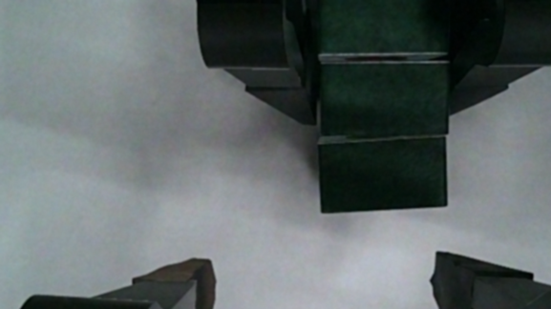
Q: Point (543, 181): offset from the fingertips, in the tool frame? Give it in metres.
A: right by 0.077 metres, up by 0.010 metres, forward by 0.057 metres
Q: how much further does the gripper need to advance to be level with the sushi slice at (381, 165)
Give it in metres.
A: around 0.017 metres
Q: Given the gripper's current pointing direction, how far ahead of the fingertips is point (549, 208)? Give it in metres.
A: around 0.056 metres
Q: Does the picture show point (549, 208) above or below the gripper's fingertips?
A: above
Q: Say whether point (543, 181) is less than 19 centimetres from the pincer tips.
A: yes
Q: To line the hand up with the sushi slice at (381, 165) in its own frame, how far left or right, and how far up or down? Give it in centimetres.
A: right by 1.7 centimetres, up by 2.6 centimetres
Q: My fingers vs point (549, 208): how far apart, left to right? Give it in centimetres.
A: right by 8.0 centimetres
